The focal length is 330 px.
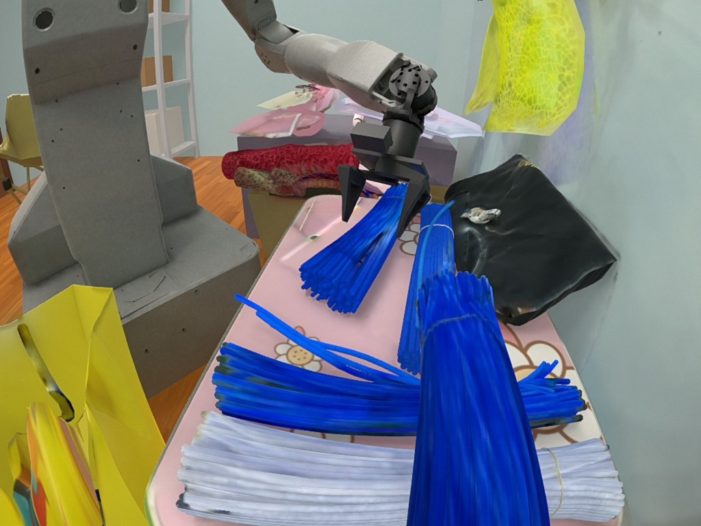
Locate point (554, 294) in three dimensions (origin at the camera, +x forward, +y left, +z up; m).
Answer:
(0.312, -0.221, -0.034)

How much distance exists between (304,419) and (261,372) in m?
0.050

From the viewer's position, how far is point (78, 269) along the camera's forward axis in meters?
0.537

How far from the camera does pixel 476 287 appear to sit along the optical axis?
267mm

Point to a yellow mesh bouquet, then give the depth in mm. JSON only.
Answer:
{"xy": [545, 89], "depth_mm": 351}

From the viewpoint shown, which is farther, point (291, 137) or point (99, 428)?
point (291, 137)

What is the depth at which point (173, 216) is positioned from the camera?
2.334ft

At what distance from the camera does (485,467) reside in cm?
13.5

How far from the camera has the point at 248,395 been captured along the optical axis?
0.751 feet

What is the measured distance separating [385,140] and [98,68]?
1.390 feet

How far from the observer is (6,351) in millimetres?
264

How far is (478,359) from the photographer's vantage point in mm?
197

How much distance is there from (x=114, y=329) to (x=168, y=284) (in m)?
0.233

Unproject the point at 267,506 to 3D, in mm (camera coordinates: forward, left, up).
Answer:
(159, 50, -146)

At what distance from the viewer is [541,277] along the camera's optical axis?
0.328 metres

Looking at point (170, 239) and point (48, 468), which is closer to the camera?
point (48, 468)

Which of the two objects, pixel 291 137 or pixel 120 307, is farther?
pixel 291 137

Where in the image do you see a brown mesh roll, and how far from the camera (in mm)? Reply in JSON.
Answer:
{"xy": [258, 183], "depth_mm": 807}

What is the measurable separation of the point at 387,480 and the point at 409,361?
0.131m
